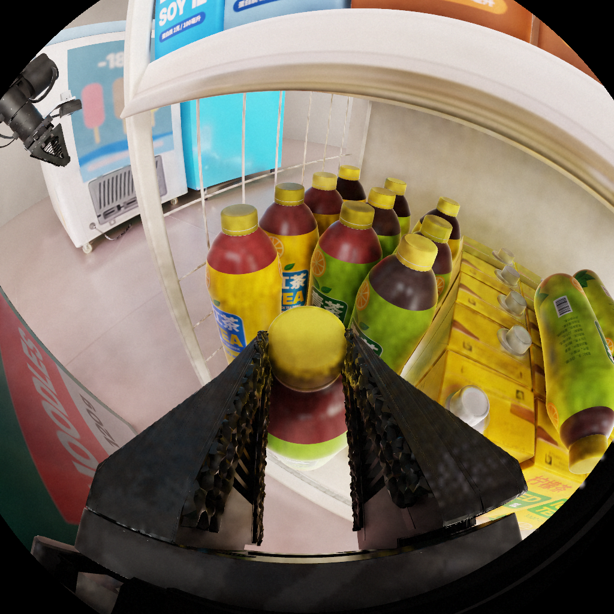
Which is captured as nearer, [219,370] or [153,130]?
[219,370]

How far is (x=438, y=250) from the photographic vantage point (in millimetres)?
219

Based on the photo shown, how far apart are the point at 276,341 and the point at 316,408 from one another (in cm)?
3.3

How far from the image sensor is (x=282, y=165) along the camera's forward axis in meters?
1.674

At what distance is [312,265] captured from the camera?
251 millimetres

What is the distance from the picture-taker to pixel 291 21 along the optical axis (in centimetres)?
4.6

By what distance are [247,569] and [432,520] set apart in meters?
0.027

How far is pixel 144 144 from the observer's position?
0.121 m

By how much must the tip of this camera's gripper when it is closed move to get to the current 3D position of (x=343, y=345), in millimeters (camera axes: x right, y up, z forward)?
(13, 1, -11)

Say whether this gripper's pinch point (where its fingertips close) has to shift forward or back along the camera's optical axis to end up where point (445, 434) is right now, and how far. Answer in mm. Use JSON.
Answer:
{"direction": "back", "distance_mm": 61}

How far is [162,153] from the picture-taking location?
0.816 metres

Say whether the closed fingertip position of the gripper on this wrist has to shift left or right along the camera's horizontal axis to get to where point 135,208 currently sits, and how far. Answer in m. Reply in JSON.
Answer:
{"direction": "left", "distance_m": 0.714}

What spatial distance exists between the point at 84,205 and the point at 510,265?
4.000 feet

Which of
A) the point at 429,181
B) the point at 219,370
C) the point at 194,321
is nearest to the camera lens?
the point at 429,181

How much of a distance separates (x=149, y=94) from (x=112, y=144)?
3.180 feet

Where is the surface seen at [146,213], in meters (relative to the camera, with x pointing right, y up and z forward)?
(-0.116, 0.067, 0.150)

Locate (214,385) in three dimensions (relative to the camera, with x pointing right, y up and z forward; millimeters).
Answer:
(-23, -19, 57)

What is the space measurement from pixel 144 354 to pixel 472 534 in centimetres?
62.9

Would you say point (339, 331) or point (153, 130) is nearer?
point (339, 331)

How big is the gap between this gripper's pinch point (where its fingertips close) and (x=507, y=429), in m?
0.157

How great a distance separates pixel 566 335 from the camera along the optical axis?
0.415ft

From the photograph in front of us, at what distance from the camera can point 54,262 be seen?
0.724m

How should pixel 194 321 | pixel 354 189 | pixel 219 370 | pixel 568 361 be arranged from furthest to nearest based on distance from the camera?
pixel 194 321 → pixel 219 370 → pixel 354 189 → pixel 568 361

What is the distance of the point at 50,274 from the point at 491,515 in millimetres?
1435

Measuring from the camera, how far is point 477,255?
0.289 m

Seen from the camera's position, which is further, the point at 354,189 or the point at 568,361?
the point at 354,189

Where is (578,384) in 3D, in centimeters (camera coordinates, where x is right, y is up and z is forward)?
(18.2, -5.2, 9.5)
